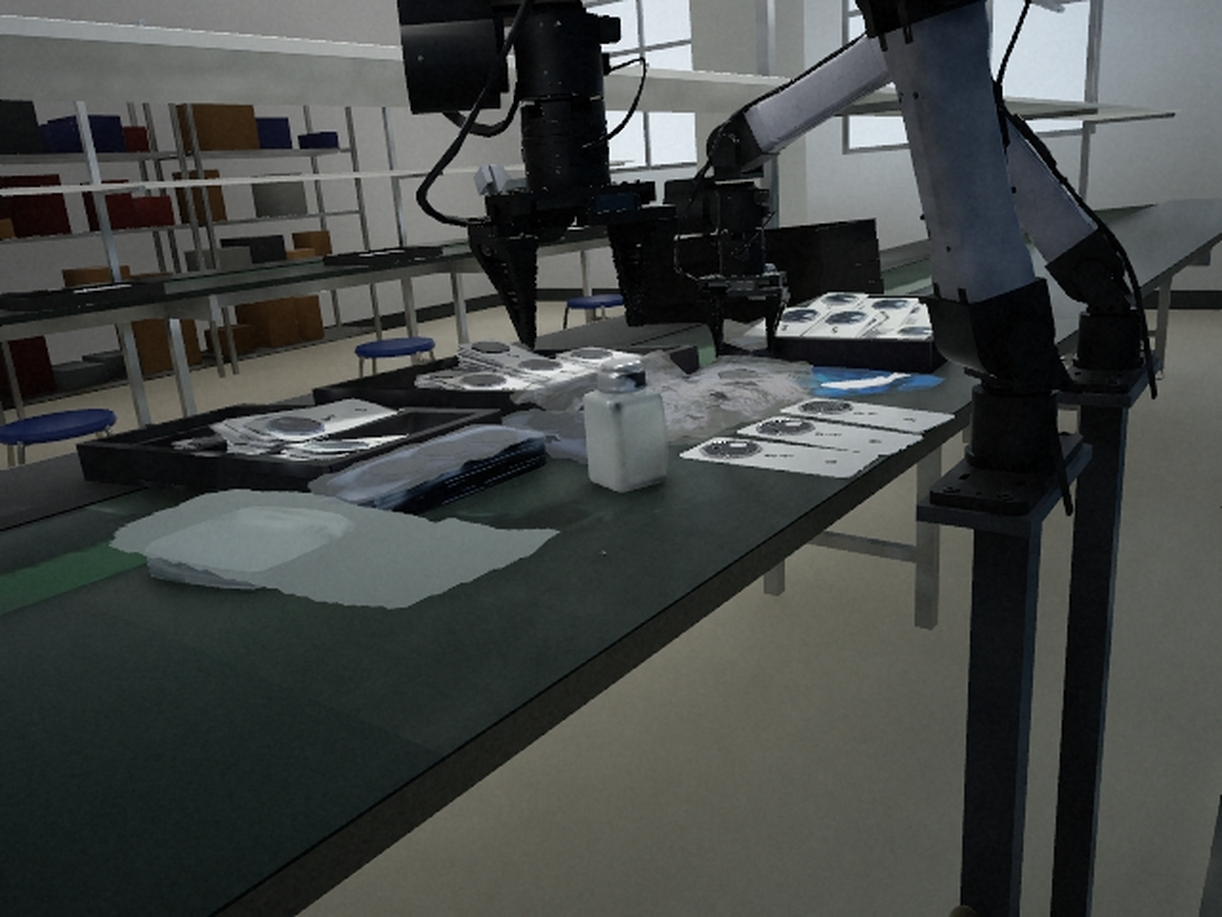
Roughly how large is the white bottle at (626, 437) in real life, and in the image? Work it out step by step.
Physical size ≈ 8.2 cm
Opposite edges: (623, 393), (630, 490)
Size in pixels = √((630 - 623)² + (490 - 393)²) = 97 px
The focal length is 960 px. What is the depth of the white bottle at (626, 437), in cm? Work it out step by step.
Depth = focal length · physical size / size in pixels = 960 · 8.2 / 97 = 81.2 cm
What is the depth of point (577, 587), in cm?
62.8
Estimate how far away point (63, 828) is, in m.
0.417
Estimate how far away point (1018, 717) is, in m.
0.790
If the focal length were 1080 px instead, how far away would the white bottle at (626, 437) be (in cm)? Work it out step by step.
Depth = focal length · physical size / size in pixels = 1080 · 8.2 / 97 = 91.3 cm
